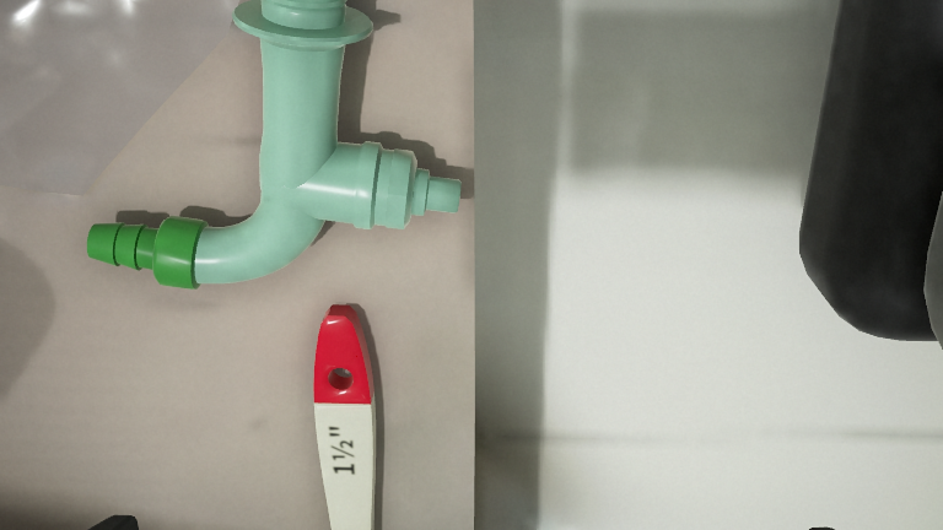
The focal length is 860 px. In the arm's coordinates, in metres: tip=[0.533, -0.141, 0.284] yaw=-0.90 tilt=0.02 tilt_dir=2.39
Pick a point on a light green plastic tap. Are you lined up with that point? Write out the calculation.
Light green plastic tap: at (295, 77)
Spot straight below the gripper: (495, 97)
Error right in the image ≈ -0.048 m
Error up in the image ≈ 0.037 m
Image right, in the arm's axes = (cos(yaw), sin(yaw)) = (cos(-0.90), sin(-0.90)) = (0.622, -0.783)
Image up, in the arm's axes = (-sin(yaw), cos(yaw)) = (0.783, 0.622)
Move = error right × image right + error up × image up = -0.048 × (0.622, -0.783) + 0.037 × (0.783, 0.622) = (-0.001, 0.061) m
Target = tip + move = (0.533, -0.141) + (-0.001, 0.061) = (0.532, -0.080) m
Distance to move = √((-0.001)² + 0.061²) = 0.061 m
Lined up (within 0.02 m)? 0.061 ≥ 0.02, so no
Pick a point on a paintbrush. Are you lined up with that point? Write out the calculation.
Paintbrush: at (353, 450)
Spot straight below the gripper: (495, 97)
Error right in the image ≈ -0.043 m
Error up in the image ≈ -0.087 m
Image right, in the arm's axes = (cos(yaw), sin(yaw)) = (cos(-0.90), sin(-0.90)) = (0.622, -0.783)
Image up, in the arm's axes = (-sin(yaw), cos(yaw)) = (0.783, 0.622)
Move = error right × image right + error up × image up = -0.043 × (0.622, -0.783) + (-0.087) × (0.783, 0.622) = (-0.095, -0.020) m
Target = tip + move = (0.533, -0.141) + (-0.095, -0.020) = (0.438, -0.161) m
Distance to move = √((-0.095)² + (-0.020)²) = 0.097 m
Lined up (within 0.02 m)? 0.097 ≥ 0.02, so no
